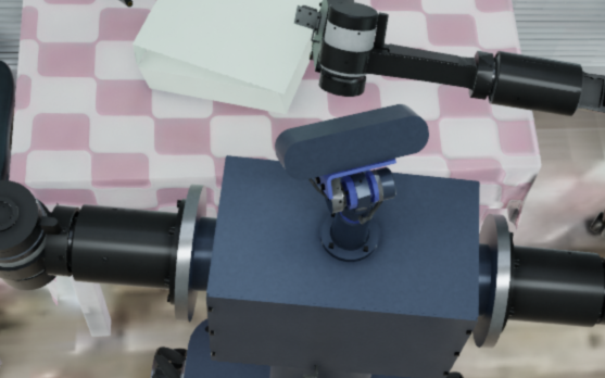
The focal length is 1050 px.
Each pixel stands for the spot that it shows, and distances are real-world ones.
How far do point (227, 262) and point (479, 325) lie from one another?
0.332 m

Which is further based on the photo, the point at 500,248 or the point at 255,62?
the point at 255,62

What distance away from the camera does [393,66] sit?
126.7 cm

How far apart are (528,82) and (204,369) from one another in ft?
3.218

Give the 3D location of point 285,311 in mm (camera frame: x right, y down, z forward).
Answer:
(-19, 137, 1192)

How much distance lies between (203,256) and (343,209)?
20.8cm

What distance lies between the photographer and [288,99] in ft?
5.233

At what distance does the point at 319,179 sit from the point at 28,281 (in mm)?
440

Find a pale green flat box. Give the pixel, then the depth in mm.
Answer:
(229, 45), 1586 mm

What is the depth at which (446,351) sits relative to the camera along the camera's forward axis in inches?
50.05

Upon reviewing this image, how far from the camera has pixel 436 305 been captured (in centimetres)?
117.8

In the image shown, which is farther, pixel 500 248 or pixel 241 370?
pixel 241 370

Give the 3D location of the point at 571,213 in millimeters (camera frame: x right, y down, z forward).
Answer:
(647, 59, 2488)

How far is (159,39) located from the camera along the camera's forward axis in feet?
5.206

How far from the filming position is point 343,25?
4.063 ft

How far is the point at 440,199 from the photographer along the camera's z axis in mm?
1240

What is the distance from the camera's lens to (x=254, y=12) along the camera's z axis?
161.5cm

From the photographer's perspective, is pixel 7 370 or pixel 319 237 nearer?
pixel 319 237
